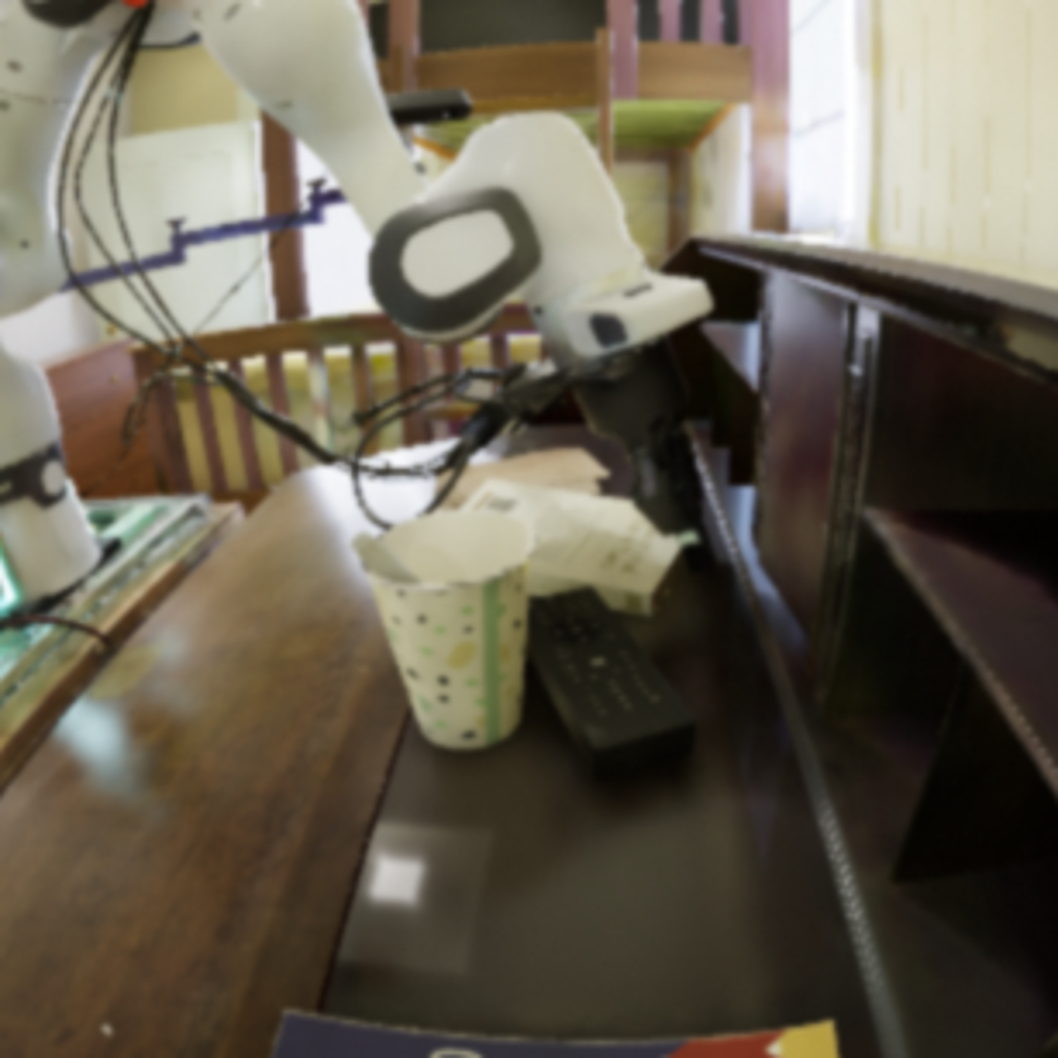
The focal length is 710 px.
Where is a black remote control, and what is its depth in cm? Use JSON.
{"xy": [587, 646], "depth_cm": 41.9}
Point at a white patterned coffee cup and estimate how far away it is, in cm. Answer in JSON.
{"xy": [466, 553], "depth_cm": 39.5}
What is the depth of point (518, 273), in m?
0.41
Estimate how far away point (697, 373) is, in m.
0.89
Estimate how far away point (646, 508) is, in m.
0.47
